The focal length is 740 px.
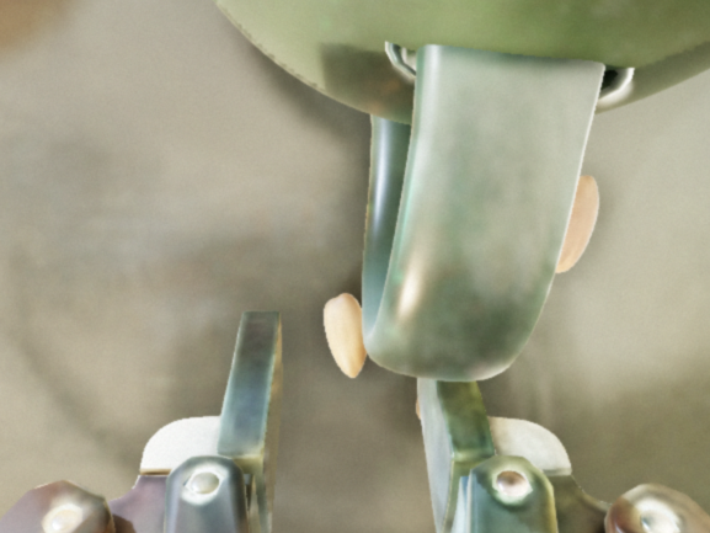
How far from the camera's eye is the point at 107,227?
0.162 metres

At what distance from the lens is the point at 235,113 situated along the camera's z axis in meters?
0.160

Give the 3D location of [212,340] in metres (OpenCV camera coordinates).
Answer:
(-0.032, 0.017, 0.166)

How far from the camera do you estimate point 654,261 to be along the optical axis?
167 millimetres

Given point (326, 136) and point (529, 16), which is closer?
point (529, 16)

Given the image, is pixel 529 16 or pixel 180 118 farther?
pixel 180 118

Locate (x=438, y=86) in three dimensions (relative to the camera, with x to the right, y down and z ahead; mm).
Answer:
(8, -17, 72)

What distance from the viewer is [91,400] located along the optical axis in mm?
166

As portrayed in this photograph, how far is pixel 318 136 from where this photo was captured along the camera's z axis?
0.530 feet

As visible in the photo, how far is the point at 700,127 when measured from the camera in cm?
16.4

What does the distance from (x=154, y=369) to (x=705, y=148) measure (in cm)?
13.1

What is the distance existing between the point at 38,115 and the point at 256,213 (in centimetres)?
5.2

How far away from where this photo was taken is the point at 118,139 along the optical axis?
160mm

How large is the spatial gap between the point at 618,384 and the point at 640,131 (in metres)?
0.057

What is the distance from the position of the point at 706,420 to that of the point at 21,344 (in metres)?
0.156

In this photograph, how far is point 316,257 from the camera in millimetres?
164

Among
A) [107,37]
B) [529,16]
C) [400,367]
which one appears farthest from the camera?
[107,37]

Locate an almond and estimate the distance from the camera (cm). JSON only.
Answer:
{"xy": [346, 329], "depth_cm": 16.0}
